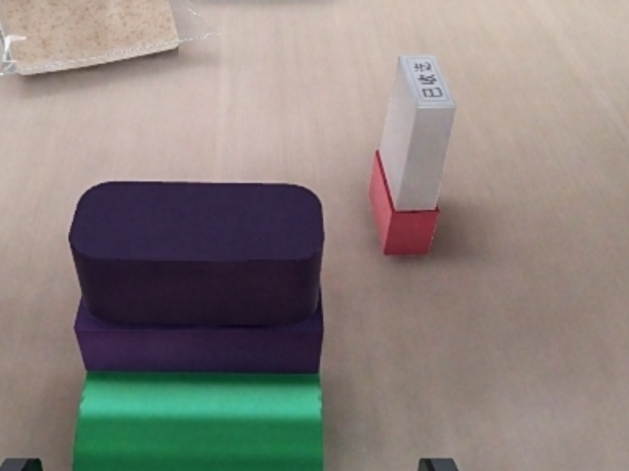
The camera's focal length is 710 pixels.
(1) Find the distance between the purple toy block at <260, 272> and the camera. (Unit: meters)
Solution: 0.162
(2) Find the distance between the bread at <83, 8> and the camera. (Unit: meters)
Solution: 0.340
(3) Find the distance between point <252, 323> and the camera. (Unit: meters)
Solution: 0.174
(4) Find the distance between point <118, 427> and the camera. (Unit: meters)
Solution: 0.172
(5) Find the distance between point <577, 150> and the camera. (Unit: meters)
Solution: 0.336
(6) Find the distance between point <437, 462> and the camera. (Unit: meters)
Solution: 0.154
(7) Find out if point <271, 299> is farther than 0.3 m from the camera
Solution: no
